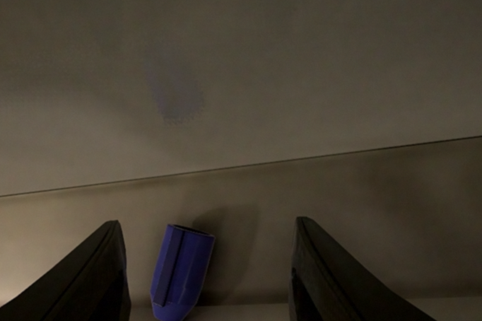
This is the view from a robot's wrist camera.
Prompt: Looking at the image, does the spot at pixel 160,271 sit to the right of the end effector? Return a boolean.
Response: False

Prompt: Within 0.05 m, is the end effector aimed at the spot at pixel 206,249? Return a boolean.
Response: True

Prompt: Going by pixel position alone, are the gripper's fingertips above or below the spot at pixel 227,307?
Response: Above

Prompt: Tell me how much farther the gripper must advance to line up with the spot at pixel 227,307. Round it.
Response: 2 cm

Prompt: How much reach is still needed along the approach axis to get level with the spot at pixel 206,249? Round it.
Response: 3 cm

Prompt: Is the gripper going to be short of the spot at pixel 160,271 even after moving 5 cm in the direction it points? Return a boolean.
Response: False

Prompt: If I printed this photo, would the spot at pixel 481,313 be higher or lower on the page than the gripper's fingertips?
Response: Lower

